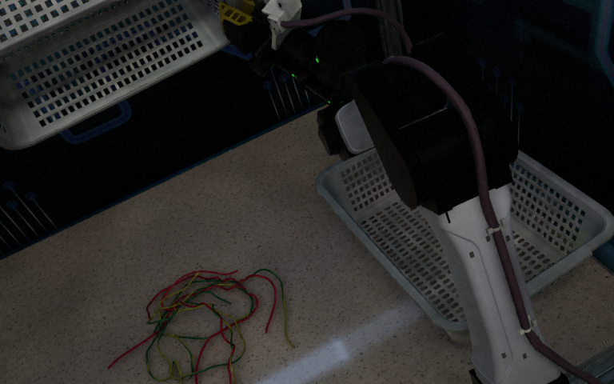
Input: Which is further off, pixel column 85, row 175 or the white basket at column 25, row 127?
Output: Pixel column 85, row 175
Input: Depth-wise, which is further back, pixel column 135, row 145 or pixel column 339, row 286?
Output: Pixel column 135, row 145
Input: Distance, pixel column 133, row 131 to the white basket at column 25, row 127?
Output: 0.316 meters
